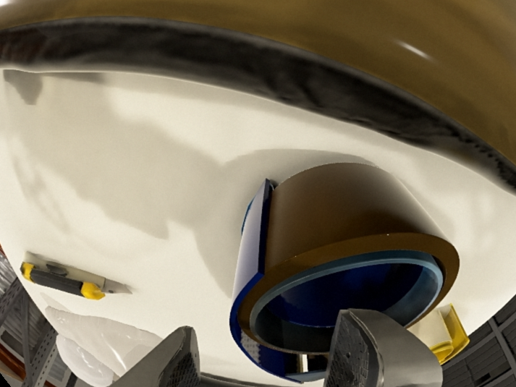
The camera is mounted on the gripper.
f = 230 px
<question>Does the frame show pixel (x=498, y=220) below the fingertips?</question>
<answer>No.</answer>
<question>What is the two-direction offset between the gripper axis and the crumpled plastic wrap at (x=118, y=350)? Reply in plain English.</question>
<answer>It needs 175 millimetres left and 150 millimetres down.</answer>
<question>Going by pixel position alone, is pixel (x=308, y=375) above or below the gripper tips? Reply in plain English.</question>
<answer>In the picture, pixel (x=308, y=375) is below the gripper tips.</answer>
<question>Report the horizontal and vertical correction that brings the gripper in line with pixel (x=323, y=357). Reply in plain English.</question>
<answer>Correction is 40 millimetres right and 76 millimetres down.</answer>
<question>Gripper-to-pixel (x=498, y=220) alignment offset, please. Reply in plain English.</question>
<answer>It needs 194 millimetres right and 18 millimetres up.</answer>
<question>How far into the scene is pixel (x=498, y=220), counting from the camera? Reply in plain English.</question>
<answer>Looks like 130 millimetres.</answer>
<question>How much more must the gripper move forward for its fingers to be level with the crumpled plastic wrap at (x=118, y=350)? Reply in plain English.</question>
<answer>Close to 78 millimetres.</answer>
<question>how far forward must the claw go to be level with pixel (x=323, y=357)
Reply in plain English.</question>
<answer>It's 46 millimetres.</answer>
